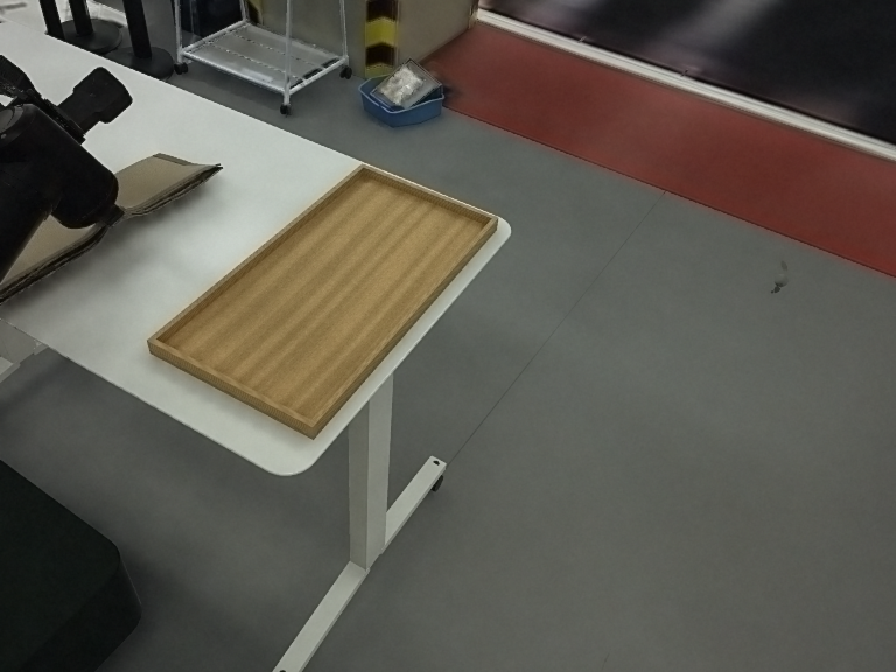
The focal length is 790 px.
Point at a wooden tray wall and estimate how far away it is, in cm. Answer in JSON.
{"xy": [232, 386], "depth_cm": 97.1}
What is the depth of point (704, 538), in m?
1.815
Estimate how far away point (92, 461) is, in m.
1.825
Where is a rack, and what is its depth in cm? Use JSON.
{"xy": [287, 65], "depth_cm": 286.8}
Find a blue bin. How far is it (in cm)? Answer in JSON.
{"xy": [406, 119], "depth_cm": 298.1}
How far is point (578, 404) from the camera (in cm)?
207.5
